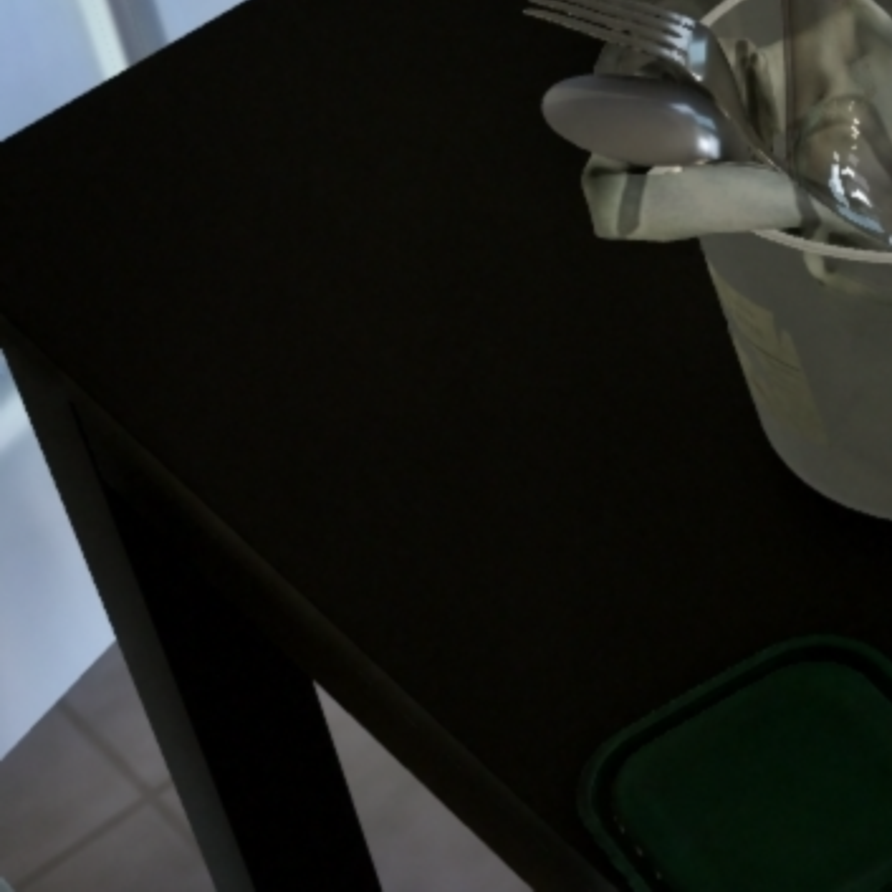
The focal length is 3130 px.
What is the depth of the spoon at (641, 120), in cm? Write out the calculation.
Real span ≈ 5.3 cm
Opposite edges: (543, 111), (737, 130)
Apparent span = √((737 − 543)² + (130 − 111)²) = 195 px
Depth = focal length × real span / apparent span = 3130 × 5.3 / 195 = 85.1 cm
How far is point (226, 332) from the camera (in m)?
0.97
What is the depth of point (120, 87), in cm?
105.6
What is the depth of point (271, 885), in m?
1.23
